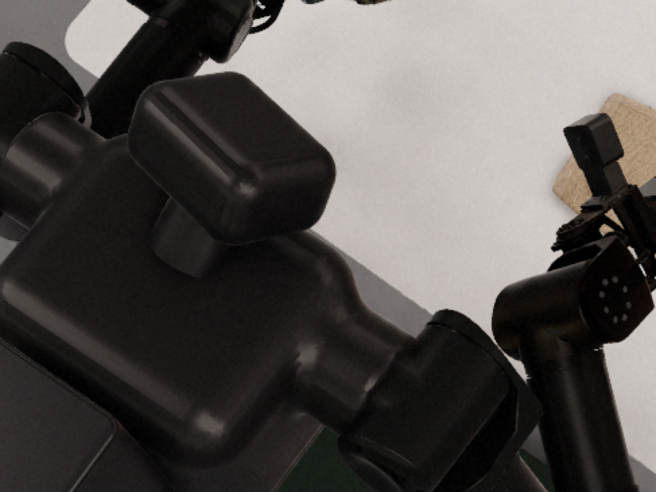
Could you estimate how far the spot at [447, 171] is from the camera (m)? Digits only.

2.43

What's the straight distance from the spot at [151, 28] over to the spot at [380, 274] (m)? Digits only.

0.43

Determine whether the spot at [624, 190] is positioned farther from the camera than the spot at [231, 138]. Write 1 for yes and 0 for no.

1

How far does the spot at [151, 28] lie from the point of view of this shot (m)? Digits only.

2.16

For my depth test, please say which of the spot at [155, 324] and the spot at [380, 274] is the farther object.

spot at [380, 274]

